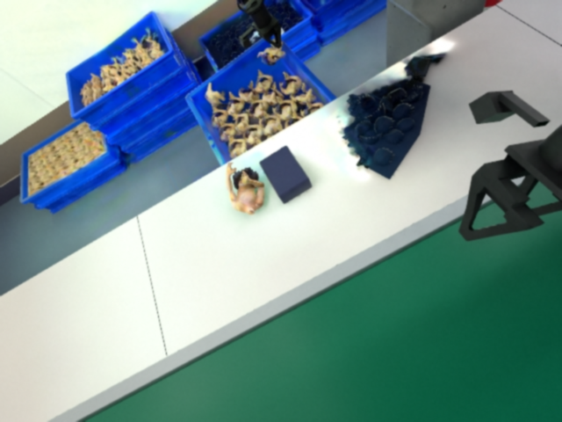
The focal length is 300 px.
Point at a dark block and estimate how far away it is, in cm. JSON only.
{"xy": [284, 165], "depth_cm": 65.8}
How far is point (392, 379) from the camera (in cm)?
48.3
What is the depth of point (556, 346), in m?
0.440
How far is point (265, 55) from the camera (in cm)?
112.2
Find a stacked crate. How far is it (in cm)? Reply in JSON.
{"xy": [131, 89], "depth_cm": 164.5}
